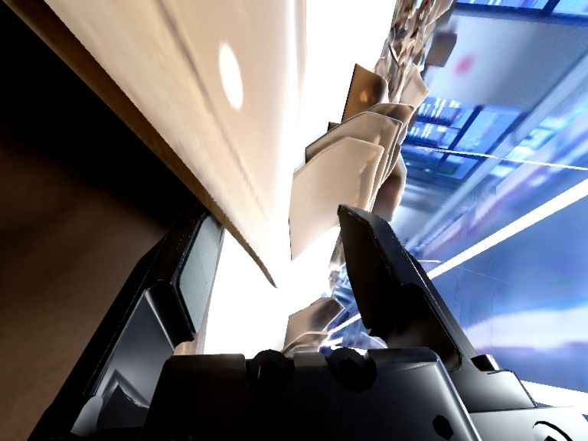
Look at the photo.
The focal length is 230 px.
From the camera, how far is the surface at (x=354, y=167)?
about 60.2cm

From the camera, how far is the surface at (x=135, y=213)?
about 11.3cm

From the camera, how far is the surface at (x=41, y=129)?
about 6.6cm

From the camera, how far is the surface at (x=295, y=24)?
about 24.1cm

